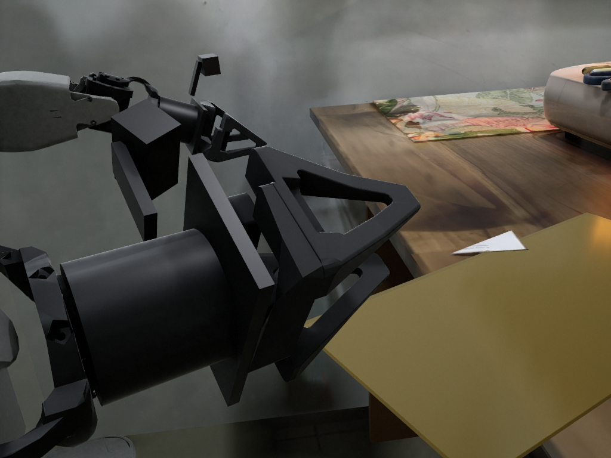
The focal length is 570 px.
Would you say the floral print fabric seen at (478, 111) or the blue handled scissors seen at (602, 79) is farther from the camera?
floral print fabric
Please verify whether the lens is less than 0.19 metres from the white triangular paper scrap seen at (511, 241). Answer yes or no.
No
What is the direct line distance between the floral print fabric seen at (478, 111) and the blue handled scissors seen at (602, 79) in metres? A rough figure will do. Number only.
0.29
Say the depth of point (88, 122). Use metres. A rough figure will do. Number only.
0.74
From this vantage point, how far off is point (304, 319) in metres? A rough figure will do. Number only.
0.23
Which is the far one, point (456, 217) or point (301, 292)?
point (456, 217)
